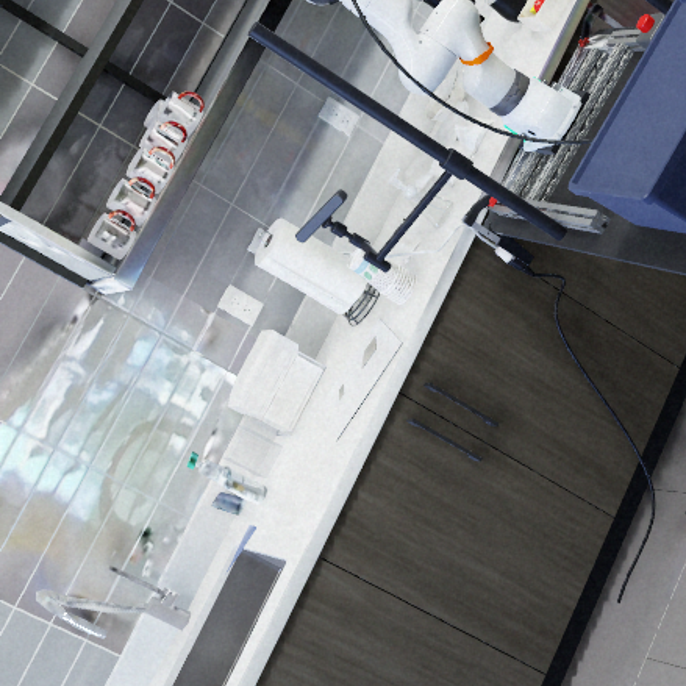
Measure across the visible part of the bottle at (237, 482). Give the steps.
True size ~ 23.2 cm
Edges: (189, 457), (265, 497)
Size in pixels = sqrt((265 - 189)**2 + (497 - 457)**2) = 86 px
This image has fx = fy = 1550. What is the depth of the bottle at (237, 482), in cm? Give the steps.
Distance = focal length * true size / size in pixels = 1550 * 23.2 / 86 = 418.1 cm
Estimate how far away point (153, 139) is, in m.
3.925
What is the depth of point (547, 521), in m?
4.056
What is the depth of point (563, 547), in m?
4.074
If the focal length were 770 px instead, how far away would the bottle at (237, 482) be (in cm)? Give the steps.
Distance = focal length * true size / size in pixels = 770 * 23.2 / 86 = 207.7 cm
